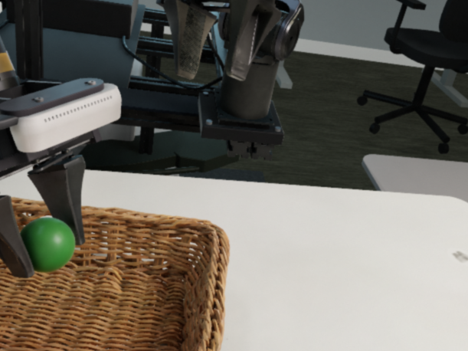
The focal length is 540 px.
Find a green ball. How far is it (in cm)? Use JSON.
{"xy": [53, 252], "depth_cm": 42.3}
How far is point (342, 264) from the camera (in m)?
0.648
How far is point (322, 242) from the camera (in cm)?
67.7
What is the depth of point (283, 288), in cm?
59.2
